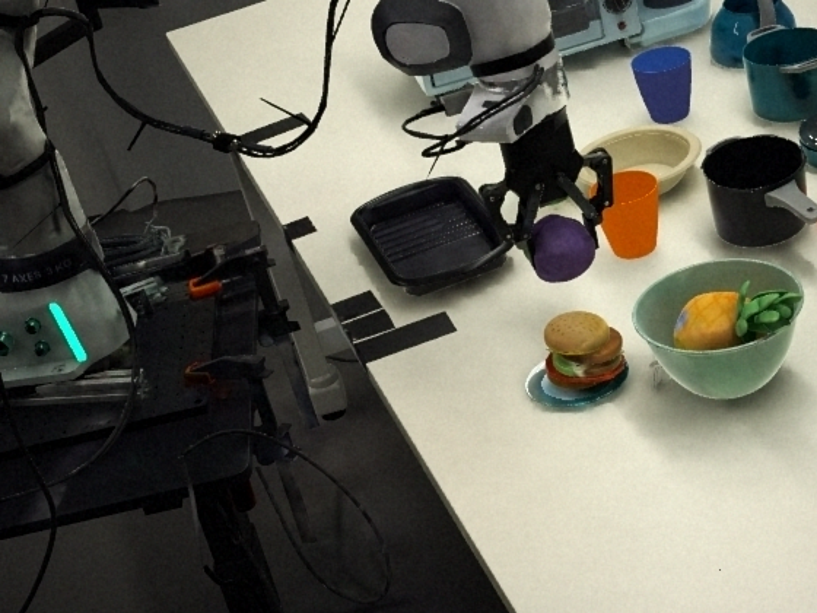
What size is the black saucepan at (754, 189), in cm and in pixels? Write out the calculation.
Actual size ~ 10.9 cm
Endpoints: (710, 204), (805, 173)
Size in the image = sqrt((805 - 710)**2 + (204 - 173)**2) = 100 px
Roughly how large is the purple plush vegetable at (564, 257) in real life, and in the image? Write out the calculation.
Actual size ~ 7.0 cm
Endpoints: (561, 216), (566, 281)
Size in the image = sqrt((566 - 561)**2 + (281 - 216)**2) = 65 px
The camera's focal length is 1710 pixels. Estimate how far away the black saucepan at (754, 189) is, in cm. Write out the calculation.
Distance from the camera = focal length * actual size / size in the image = 1710 * 10.9 / 100 = 186.4 cm
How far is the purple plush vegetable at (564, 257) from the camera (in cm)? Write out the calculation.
Distance from the camera = focal length * actual size / size in the image = 1710 * 7.0 / 65 = 184.2 cm
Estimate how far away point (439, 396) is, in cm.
177.4
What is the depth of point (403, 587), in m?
2.76
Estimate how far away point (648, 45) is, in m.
2.43
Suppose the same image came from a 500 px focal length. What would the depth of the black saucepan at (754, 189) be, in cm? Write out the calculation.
Distance from the camera = focal length * actual size / size in the image = 500 * 10.9 / 100 = 54.5 cm
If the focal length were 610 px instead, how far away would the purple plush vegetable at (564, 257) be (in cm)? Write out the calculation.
Distance from the camera = focal length * actual size / size in the image = 610 * 7.0 / 65 = 65.7 cm
